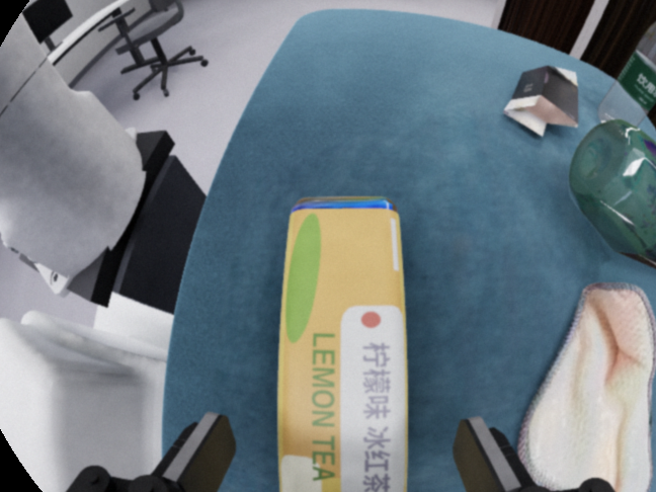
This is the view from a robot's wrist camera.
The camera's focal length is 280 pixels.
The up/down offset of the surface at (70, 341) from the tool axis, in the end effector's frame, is 0.066 m down.
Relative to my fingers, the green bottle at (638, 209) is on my right.
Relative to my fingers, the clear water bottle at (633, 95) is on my right.
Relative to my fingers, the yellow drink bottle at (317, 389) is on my left.
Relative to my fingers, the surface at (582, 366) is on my right.
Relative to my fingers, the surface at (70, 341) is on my left.
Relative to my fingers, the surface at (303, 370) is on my left.
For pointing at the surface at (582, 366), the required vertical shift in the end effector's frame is down.
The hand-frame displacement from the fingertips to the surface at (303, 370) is 0.016 m to the left, 0.020 m up and 0.014 m forward.
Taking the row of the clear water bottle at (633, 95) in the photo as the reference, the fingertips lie below it.
